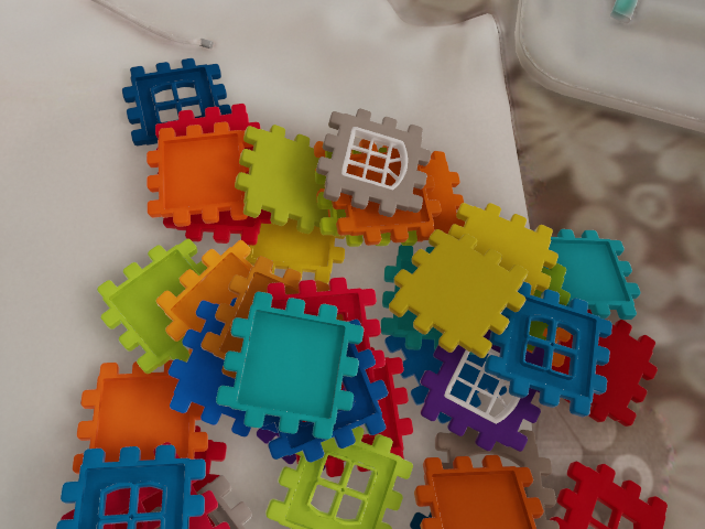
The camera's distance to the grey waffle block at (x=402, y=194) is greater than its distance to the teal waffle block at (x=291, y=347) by 4.6cm.
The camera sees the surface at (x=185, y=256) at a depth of 30.0cm.
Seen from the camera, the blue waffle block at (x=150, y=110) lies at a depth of 33.9cm.
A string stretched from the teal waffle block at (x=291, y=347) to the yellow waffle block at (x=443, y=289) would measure 7.8cm.
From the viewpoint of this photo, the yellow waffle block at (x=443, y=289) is 28.8cm away.
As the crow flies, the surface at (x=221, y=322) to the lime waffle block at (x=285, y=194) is 7.5cm.
